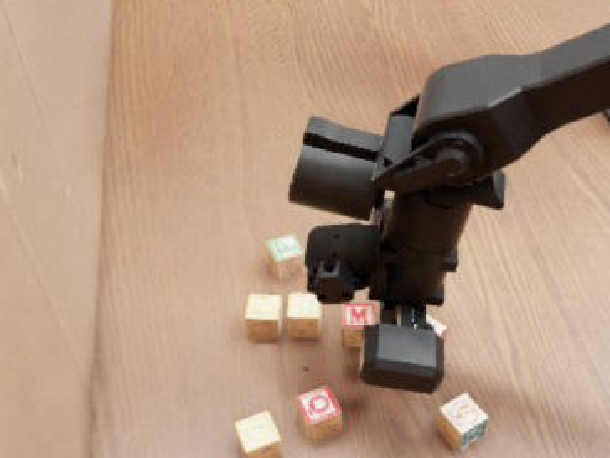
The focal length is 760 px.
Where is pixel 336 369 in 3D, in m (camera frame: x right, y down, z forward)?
(0.029, 0.129, 0.697)

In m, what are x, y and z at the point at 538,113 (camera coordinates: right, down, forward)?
(0.143, -0.071, 0.463)

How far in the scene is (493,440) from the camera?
638 millimetres

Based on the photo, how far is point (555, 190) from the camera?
2.837ft

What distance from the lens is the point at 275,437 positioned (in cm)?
61.5

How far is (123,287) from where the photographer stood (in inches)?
30.64

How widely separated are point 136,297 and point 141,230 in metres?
0.096

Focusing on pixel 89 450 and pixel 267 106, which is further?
pixel 267 106

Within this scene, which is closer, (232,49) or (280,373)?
(280,373)

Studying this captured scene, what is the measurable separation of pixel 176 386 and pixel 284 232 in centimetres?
21.6

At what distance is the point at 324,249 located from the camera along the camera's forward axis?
599 millimetres

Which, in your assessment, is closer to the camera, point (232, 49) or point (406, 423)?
point (406, 423)

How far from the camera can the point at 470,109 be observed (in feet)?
1.514

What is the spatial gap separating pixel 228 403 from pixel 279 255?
160mm

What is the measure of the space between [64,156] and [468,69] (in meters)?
0.389

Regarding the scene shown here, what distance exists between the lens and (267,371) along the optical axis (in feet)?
2.292

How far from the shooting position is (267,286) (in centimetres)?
77.4

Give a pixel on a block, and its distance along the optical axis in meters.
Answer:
[263,447], 0.611 meters
